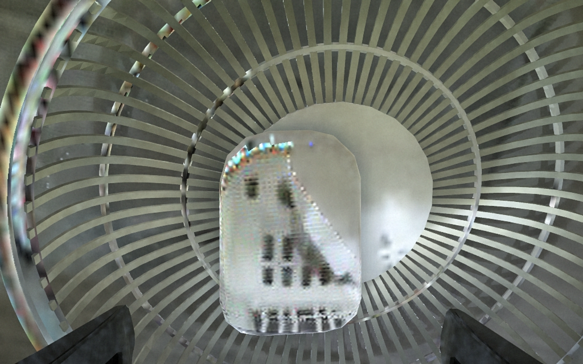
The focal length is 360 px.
| the spot at pixel column 150, row 62 relative offset (hand frame) | 47 millimetres left; 66 millimetres up; 55 millimetres forward |
| camera range to the spot at pixel column 218, row 297 | 169 millimetres |
| shift to point the fingers at the spot at pixel column 344, row 116 | 23 millimetres right; 44 millimetres up |
| distance camera to the spot at pixel column 344, row 116 | 146 millimetres |
